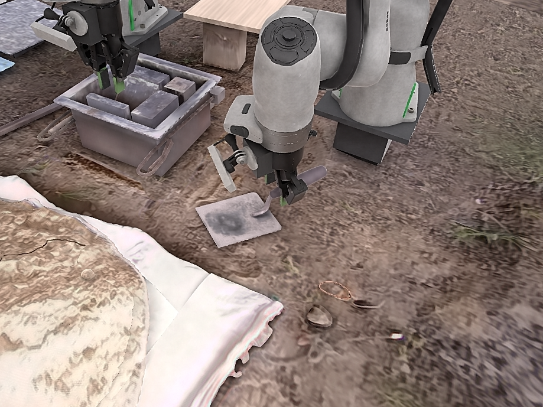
The camera is separated from the grey metal mold near <146, 139> by 83 centimetres.
The pale wooden stand near <239, 2> appears at a camera distance of 120 centimetres.
From the viewpoint of this photo, the point at <475, 338> is 68 centimetres away.
Measured from the camera, the closer of the point at <241, 143> and the grey metal trowel near <233, 212> is the grey metal trowel near <233, 212>.
Comparing the point at <305, 28> with the point at <258, 208>, the nearer to the camera is the point at <305, 28>.
Between the point at <440, 329> and the point at <60, 96>, the more distant from the lens is the point at <60, 96>.
